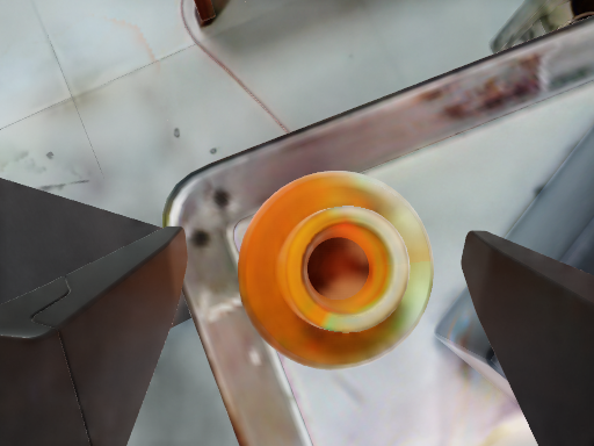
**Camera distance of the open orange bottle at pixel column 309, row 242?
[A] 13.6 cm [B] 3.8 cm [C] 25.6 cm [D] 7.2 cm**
[D]

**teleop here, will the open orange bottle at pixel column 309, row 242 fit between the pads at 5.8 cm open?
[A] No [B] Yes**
[B]

